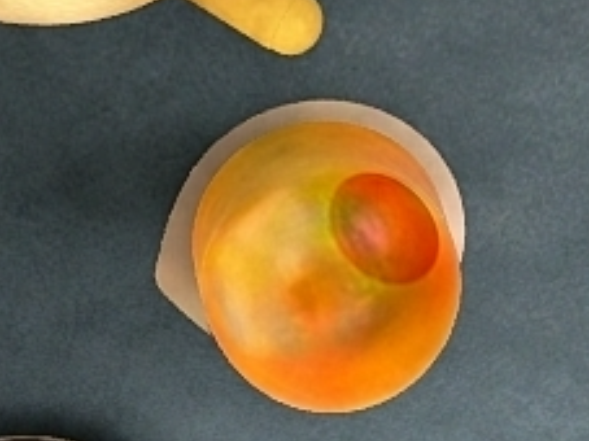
Compare the depth of the orange round toy at x=323, y=216 and point x=512, y=273; which is closer to the camera? Answer in a sentence.
The orange round toy at x=323, y=216 is nearer the lens.

How far away from the viewer does point x=330, y=374 sit, in millimetres? Tell me briefly.
Looks like 159 millimetres.

For this image, is point x=452, y=162 less than 380 millimetres away from the camera?
yes

